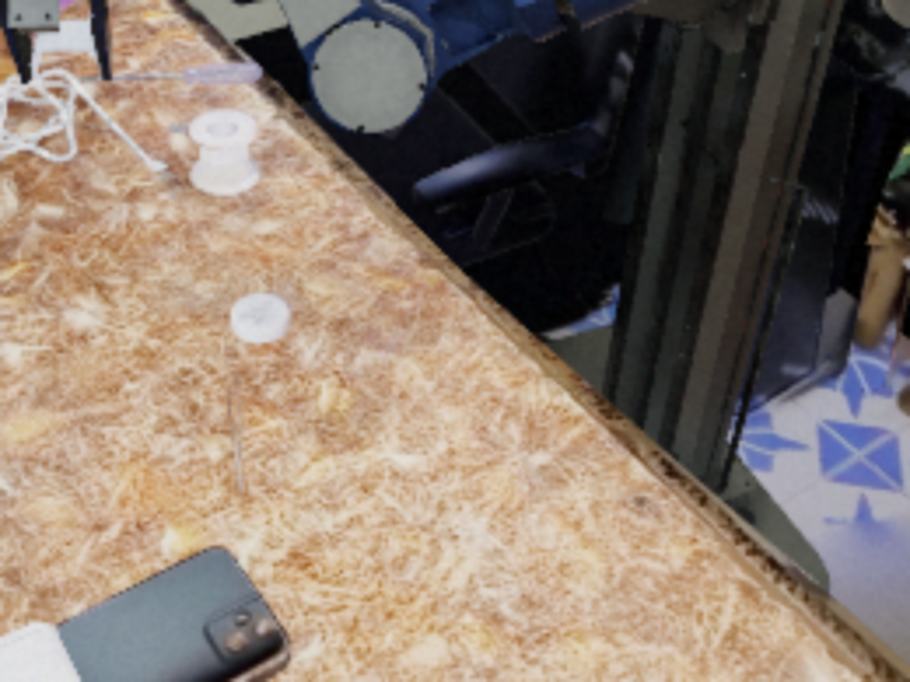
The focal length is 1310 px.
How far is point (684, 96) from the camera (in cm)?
136.1
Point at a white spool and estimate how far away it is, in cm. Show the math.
Position in the image: (215, 173)
Edges: (222, 108), (222, 195)
Size in the image = 195 − 108 = 87 px
Real size ≈ 6.6 cm
Depth = focal length × real size / size in the image = 1310 × 6.6 / 87 = 99.4 cm
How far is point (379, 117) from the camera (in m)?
0.67
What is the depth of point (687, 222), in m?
1.43
